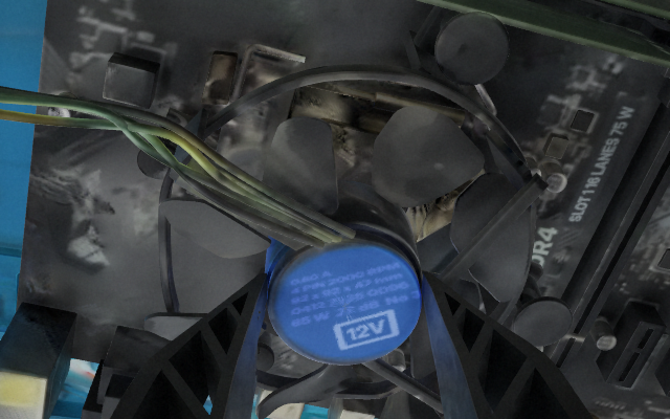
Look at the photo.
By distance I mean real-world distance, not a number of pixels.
Q: Please determine how far apart point [414, 171] and point [286, 207] are.
A: 2.9 cm
Q: whether point [286, 207] is farther from the viewer than point [545, 127]
A: No
Q: Point [414, 171]: more than 30 cm from the lens or not?
A: No
